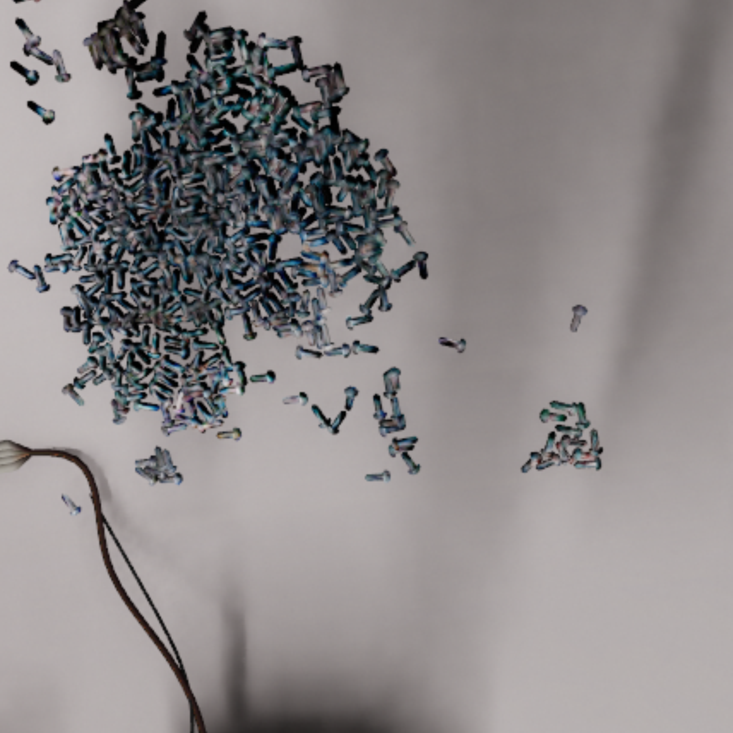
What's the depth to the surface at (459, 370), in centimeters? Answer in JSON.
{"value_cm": 24.1}
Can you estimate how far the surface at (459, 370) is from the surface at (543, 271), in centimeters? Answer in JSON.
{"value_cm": 3.6}
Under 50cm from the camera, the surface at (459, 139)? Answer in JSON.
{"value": true}
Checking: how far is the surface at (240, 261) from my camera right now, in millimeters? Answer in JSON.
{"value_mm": 231}
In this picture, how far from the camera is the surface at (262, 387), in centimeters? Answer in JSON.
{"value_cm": 24.7}
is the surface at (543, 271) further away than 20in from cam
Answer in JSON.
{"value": false}
